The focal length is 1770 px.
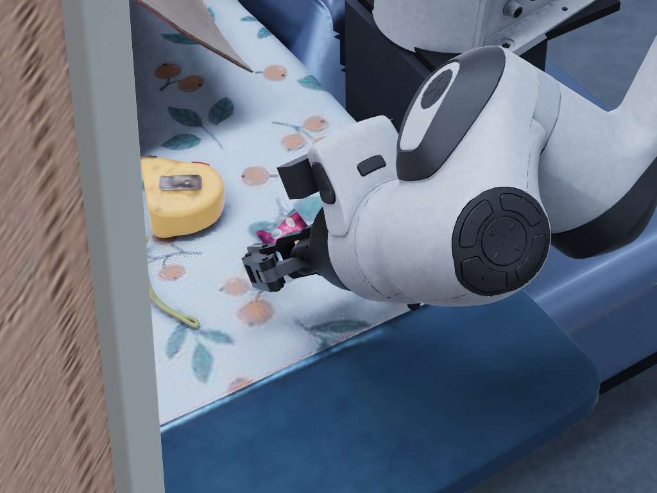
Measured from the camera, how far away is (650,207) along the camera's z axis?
1209 millimetres

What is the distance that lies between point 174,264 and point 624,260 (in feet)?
2.539

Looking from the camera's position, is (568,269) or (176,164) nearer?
(176,164)

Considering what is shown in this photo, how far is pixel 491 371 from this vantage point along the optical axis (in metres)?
1.378

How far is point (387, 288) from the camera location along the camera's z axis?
1221 millimetres

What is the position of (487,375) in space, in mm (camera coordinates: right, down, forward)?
(124, 100, 1375)

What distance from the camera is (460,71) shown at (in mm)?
1174

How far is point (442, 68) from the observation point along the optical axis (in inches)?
47.54

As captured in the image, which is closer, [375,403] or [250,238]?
[375,403]

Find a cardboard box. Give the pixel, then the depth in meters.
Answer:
(206, 34), 1.527 meters

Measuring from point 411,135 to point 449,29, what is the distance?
45.3 centimetres

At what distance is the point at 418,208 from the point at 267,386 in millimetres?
275

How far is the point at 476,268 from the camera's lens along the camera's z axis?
1.123 meters

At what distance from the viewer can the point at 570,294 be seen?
2040mm

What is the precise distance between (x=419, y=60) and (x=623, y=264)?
1.763ft

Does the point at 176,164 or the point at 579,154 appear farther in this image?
the point at 176,164

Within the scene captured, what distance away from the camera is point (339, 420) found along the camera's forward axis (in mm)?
1346

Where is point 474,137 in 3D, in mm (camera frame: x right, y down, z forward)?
(95, -71, 1155)

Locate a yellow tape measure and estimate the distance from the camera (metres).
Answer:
(194, 183), 1.475 metres
